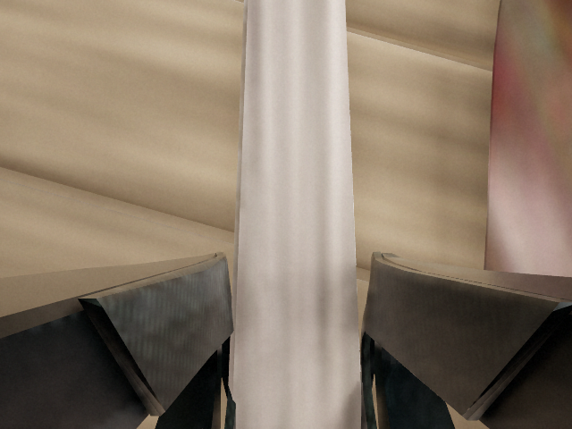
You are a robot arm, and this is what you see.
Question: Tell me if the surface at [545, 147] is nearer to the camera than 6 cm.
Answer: no

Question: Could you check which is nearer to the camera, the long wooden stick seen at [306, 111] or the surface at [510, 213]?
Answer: It looks like the long wooden stick seen at [306, 111] is nearer.

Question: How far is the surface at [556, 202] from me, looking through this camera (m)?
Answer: Somewhere near 0.115 m.

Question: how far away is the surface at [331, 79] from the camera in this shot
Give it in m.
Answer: 0.084 m or so.

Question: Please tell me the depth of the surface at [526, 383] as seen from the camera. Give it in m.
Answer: The surface at [526, 383] sits about 0.040 m away.

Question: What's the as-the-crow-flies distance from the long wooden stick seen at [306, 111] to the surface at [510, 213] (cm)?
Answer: About 4.8 cm apart.

